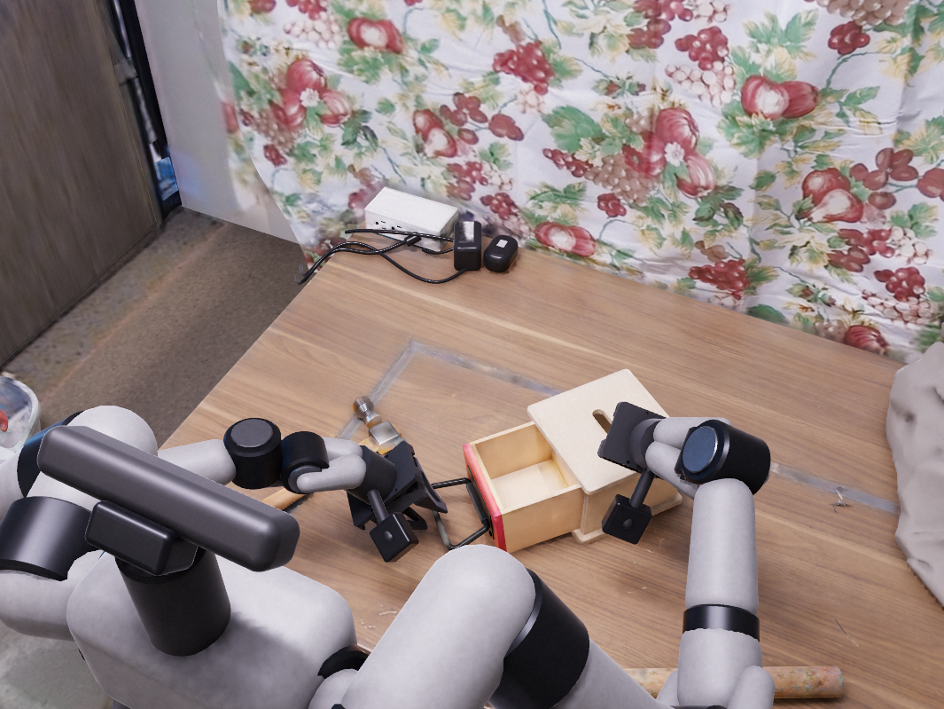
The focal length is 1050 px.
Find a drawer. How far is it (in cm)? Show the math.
Location: (529, 493)
Opposite edges: (485, 437), (523, 547)
Span in the image = √((523 − 485)² + (547 − 437)²) = 116 px
Actual span ≈ 14.2 cm
Distance from the camera = focal length × actual span ÷ span in the image = 1050 × 14.2 ÷ 116 = 128.5 cm
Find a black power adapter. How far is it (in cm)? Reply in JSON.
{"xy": [468, 237], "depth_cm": 165.4}
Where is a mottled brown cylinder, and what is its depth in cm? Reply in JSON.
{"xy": [785, 678], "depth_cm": 113.4}
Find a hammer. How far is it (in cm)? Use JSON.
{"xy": [388, 434], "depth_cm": 141.7}
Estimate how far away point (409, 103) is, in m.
1.628
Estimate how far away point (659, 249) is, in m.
1.560
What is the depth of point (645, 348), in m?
1.532
